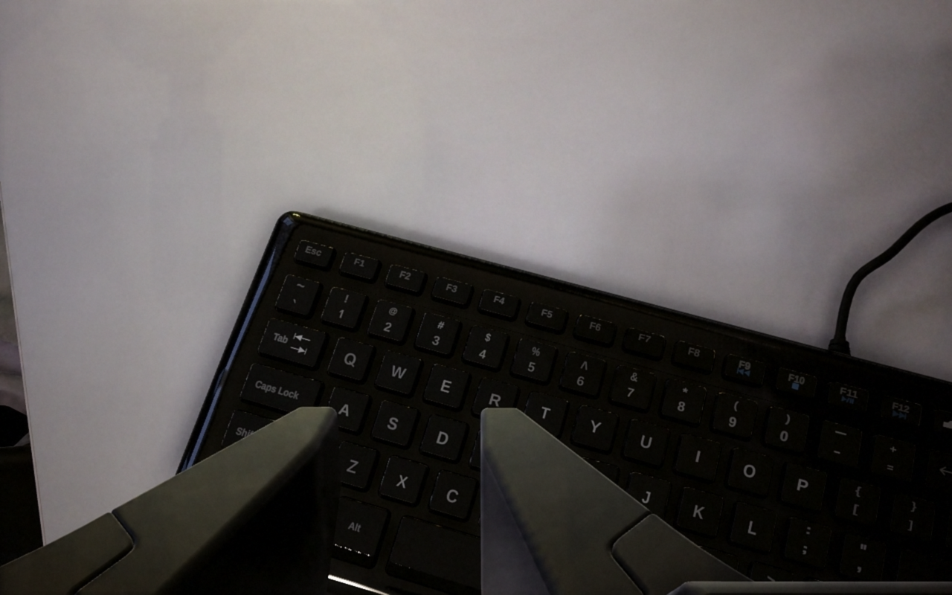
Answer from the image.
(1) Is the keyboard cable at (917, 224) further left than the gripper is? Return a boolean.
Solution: False
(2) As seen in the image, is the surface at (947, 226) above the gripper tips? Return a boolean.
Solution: True
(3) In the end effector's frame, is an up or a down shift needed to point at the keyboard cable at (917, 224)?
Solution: Down
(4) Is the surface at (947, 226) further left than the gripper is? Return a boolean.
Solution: False
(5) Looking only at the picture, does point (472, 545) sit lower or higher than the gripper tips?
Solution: Lower
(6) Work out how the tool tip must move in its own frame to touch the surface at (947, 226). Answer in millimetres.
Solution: Right by 208 millimetres / down by 55 millimetres / forward by 309 millimetres
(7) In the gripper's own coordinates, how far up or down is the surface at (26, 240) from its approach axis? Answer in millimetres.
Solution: Down by 61 millimetres
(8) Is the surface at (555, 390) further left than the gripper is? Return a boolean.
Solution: False
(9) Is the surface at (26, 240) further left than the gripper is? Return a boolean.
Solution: True
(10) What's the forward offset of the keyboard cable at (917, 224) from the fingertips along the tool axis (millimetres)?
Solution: 289 millimetres
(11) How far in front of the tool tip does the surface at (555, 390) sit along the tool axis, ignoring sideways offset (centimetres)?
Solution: 23.9 centimetres
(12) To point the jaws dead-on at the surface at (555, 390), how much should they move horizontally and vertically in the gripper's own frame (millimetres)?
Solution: Right by 37 millimetres / down by 100 millimetres
